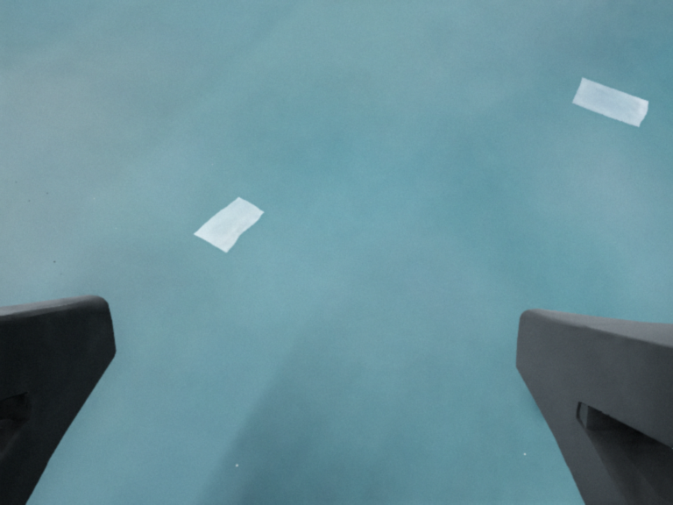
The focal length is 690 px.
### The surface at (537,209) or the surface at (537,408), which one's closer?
Between the surface at (537,408) and the surface at (537,209), the lens is nearest to the surface at (537,408).

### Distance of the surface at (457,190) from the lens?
Along the camera's viewing axis, the surface at (457,190) is 21 centimetres out.

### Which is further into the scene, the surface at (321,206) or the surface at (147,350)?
Measured from the camera, the farther of the surface at (321,206) and the surface at (147,350) is the surface at (321,206).

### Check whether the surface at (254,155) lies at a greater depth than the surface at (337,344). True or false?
True.

